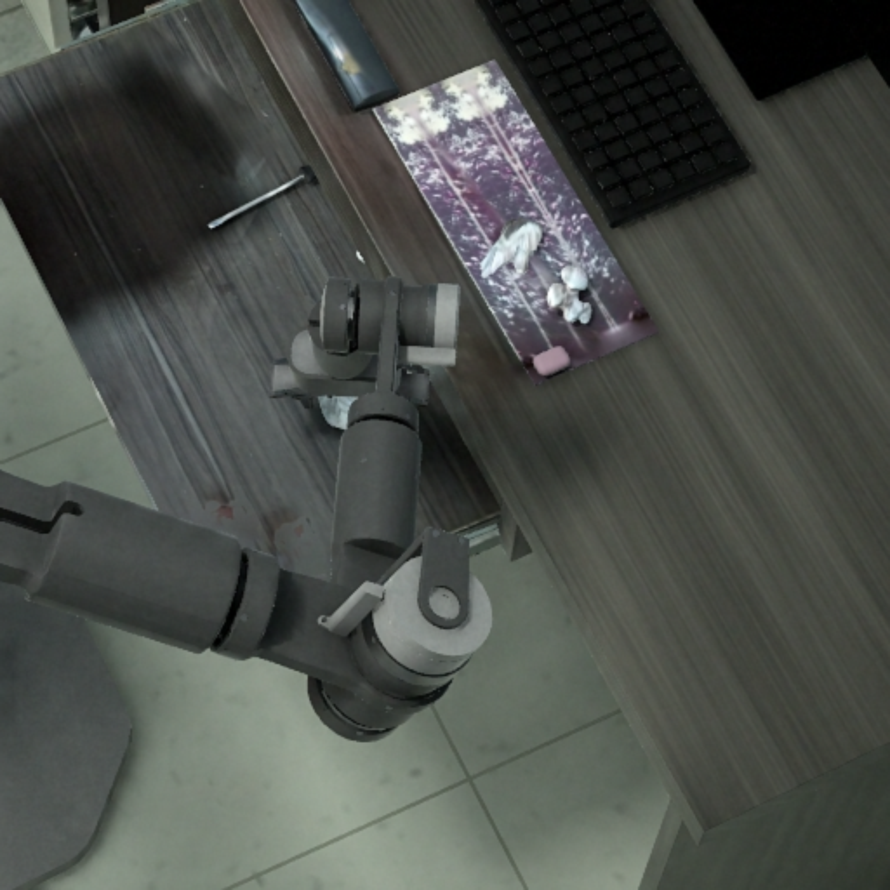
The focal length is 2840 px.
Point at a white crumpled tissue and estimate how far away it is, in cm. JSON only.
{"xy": [522, 232], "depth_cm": 244.4}
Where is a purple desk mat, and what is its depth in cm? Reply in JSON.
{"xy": [501, 160], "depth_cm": 249.0}
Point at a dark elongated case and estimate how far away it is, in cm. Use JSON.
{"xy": [345, 26], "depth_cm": 252.8}
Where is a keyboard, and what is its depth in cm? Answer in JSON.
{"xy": [604, 117], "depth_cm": 249.2}
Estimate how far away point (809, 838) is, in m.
2.566
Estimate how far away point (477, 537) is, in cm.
245.5
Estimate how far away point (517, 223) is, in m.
2.448
